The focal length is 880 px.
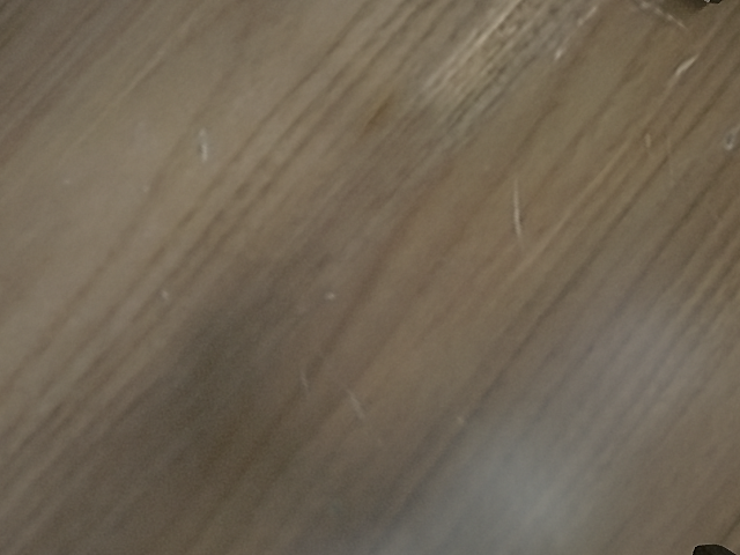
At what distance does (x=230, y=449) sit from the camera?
0.767 feet

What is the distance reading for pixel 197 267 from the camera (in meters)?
0.24

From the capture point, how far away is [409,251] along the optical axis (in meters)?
0.24

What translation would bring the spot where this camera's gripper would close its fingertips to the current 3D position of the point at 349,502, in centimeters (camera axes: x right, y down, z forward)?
(-0.3, 2.0, 12.4)

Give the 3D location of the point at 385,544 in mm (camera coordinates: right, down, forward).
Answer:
(4, 70, 231)

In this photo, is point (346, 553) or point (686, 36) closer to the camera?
point (346, 553)

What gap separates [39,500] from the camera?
231 millimetres

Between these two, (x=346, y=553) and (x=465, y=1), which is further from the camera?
(x=465, y=1)

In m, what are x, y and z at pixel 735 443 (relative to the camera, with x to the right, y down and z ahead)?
(0.097, 0.044, 0.237)

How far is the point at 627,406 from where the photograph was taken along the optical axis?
0.24 metres

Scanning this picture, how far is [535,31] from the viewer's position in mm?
253

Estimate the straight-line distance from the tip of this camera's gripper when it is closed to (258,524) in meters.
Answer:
0.13

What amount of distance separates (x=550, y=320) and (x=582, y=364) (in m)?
0.01

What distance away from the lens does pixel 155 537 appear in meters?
0.23

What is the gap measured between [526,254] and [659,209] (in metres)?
0.04

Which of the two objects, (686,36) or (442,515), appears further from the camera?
(686,36)

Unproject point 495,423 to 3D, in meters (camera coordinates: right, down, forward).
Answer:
(0.033, 0.039, 0.236)

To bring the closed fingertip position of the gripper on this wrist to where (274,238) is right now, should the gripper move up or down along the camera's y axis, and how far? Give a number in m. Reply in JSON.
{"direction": "up", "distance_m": 0.049}

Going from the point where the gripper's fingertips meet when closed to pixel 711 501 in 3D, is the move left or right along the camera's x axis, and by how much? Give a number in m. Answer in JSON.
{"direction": "right", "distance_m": 0.093}

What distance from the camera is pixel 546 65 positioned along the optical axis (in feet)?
0.82

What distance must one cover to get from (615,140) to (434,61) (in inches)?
2.18

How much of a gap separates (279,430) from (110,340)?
2.04 inches

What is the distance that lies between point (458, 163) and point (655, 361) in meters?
0.08

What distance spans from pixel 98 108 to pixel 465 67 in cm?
10.4

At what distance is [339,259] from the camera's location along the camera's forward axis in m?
0.24
